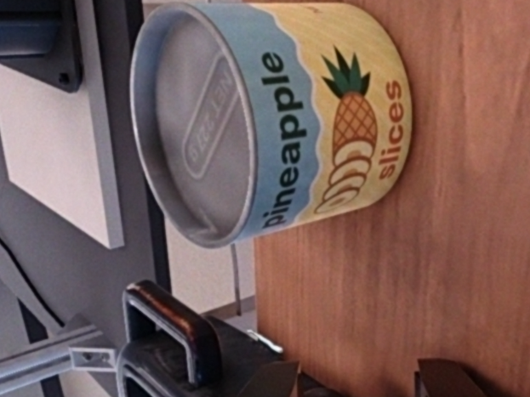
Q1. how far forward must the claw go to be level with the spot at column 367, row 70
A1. Roughly 0.8 cm ahead of the tips.

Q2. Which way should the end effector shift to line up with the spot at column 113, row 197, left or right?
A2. Hmm, left.

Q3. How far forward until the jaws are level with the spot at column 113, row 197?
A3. The spot at column 113, row 197: 20.0 cm.

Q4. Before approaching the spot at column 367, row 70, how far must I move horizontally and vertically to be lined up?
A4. Move the gripper 0.1 cm right and 9.4 cm up.

